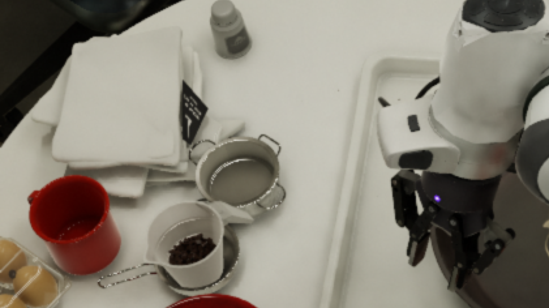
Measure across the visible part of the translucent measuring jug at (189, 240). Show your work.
True size ≈ 9.2 cm
Endpoints: (170, 273), (213, 202)
Size in pixels = √((213 - 170)² + (273 - 202)²) = 83 px
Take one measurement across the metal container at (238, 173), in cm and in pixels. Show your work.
True size ≈ 9.6 cm
Endpoints: (195, 173), (278, 173)
Size in pixels = 278 - 195 = 83 px
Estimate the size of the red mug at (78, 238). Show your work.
True size ≈ 11.3 cm
Endpoints: (58, 178), (90, 273)
Size in pixels = √((90 - 58)² + (273 - 178)²) = 100 px
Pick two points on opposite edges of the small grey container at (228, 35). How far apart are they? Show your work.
True size ≈ 4.3 cm
Endpoints: (214, 41), (247, 29)
Size in pixels = √((247 - 214)² + (41 - 29)²) = 35 px
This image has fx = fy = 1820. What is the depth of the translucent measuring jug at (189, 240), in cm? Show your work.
Distance from the camera = focal length · true size / size in pixels = 1820 · 9.2 / 83 = 201.7 cm
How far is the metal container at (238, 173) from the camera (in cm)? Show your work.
Distance from the camera = focal length · true size / size in pixels = 1820 · 9.6 / 83 = 210.5 cm
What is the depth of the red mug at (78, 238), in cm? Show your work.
Distance from the camera = focal length · true size / size in pixels = 1820 · 11.3 / 100 = 205.7 cm
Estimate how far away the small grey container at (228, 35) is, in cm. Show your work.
Distance from the camera = focal length · true size / size in pixels = 1820 · 4.3 / 35 = 223.6 cm
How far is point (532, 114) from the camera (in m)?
1.58
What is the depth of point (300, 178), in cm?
210.2
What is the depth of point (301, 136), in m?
2.13
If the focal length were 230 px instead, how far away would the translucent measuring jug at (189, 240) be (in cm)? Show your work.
Distance from the camera = focal length · true size / size in pixels = 230 · 9.2 / 83 = 25.5 cm
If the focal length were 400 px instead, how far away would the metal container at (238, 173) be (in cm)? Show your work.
Distance from the camera = focal length · true size / size in pixels = 400 · 9.6 / 83 = 46.3 cm
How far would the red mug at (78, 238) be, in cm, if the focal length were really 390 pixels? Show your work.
Distance from the camera = focal length · true size / size in pixels = 390 · 11.3 / 100 = 44.1 cm
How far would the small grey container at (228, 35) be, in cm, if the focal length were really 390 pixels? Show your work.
Distance from the camera = focal length · true size / size in pixels = 390 · 4.3 / 35 = 47.9 cm
